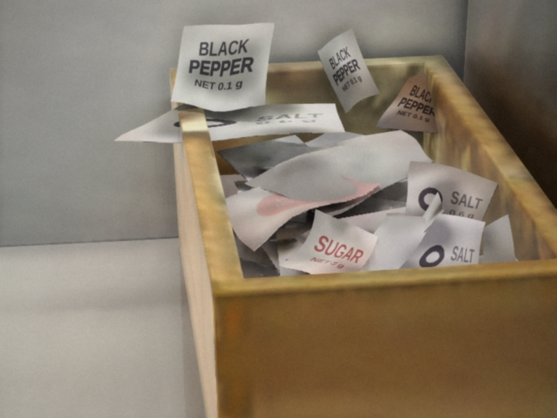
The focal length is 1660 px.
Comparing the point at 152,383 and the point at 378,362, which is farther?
the point at 152,383

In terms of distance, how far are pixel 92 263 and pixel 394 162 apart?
12.3 cm

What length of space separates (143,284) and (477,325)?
17.2cm

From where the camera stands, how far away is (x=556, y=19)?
43.9cm

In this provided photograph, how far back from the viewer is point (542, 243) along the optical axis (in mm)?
403

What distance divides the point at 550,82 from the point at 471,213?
4.3 cm

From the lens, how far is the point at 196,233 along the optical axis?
1.409ft

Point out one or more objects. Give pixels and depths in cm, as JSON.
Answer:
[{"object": "sugar packet", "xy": [333, 247], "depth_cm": 42.2}, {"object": "pepper packet", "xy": [215, 81], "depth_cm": 49.6}, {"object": "small packet", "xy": [494, 233], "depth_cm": 40.5}]

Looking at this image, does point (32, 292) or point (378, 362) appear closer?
point (378, 362)

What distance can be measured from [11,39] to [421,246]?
18.6 centimetres

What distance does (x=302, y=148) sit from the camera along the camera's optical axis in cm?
50.9

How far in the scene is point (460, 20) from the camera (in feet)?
1.788

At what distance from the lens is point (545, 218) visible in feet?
1.351

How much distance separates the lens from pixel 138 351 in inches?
19.15

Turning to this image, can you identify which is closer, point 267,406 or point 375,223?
point 267,406

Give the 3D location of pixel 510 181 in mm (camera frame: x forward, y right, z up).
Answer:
(436, 61, 7)

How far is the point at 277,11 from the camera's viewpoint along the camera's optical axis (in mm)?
538

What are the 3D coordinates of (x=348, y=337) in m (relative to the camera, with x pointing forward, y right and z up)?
(0.382, 0.016, -0.029)
